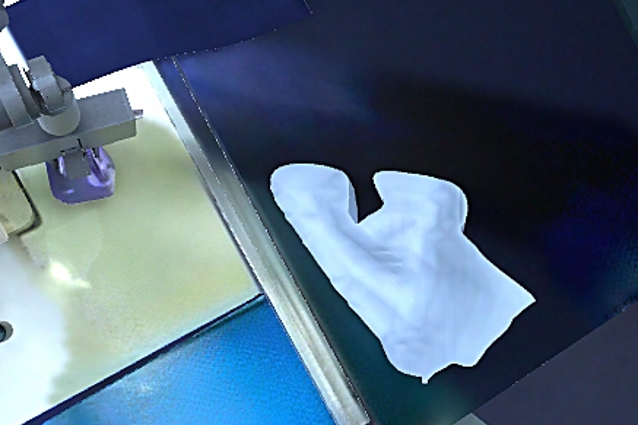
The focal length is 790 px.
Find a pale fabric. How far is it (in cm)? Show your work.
Location: (434, 270)
Endpoints: (338, 292), (467, 203)
Apparent span = sqrt((467 - 338)^2 + (292 - 203)^2) = 157 px
True span ≈ 25.4 cm
Distance = focal length * true span / apparent span = 790 * 25.4 / 157 = 127.8 cm
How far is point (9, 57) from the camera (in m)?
1.151
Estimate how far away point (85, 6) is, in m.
1.191
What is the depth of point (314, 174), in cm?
128.3
